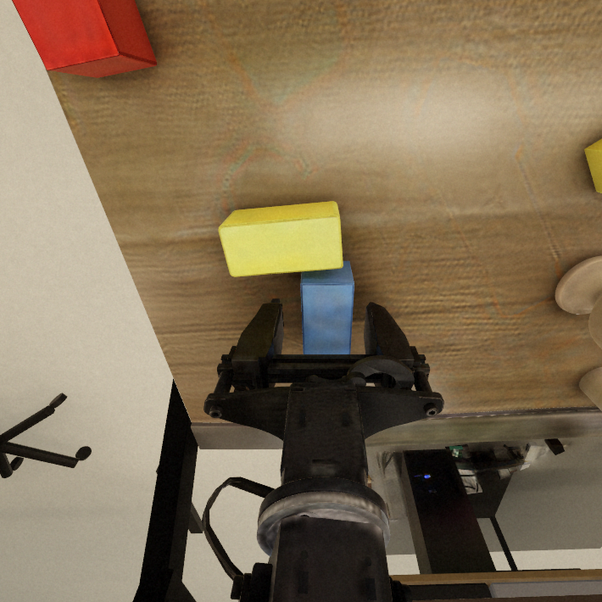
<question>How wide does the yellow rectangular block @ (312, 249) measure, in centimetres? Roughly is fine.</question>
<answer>roughly 4 cm</answer>
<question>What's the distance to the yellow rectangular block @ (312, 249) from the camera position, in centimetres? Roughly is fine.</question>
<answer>roughly 16 cm</answer>
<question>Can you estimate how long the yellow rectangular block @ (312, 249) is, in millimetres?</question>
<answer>roughly 60 mm</answer>
